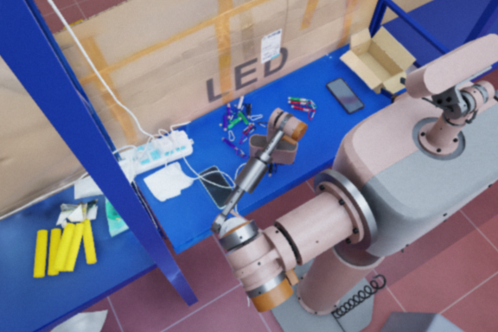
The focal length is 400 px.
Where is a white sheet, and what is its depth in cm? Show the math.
Pixel: (164, 184)
Opposite edges: (151, 191), (184, 173)
Size in the image = sqrt((184 - 151)^2 + (191 - 173)^2) = 38 px
Physical size ≈ 12.4 cm
Depth = focal length * physical size / size in the image = 400 * 12.4 / 38 = 130.5 cm
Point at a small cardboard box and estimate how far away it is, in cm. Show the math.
Pixel: (368, 58)
Opposite edges: (360, 78), (397, 41)
Size in the image = sqrt((397 - 360)^2 + (78 - 41)^2) = 52 px
Physical size ≈ 20.4 cm
Depth = focal length * physical size / size in the image = 400 * 20.4 / 52 = 156.9 cm
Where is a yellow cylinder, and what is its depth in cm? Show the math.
Pixel: (42, 242)
Opposite edges: (38, 277), (42, 230)
Size in the image = sqrt((42 - 38)^2 + (277 - 230)^2) = 47 px
Physical size ≈ 14.5 cm
Depth = focal length * physical size / size in the image = 400 * 14.5 / 47 = 123.4 cm
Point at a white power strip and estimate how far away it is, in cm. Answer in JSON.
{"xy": [148, 164], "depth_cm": 134.7}
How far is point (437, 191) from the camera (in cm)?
66.2
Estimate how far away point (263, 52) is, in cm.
137.1
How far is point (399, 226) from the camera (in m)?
0.682
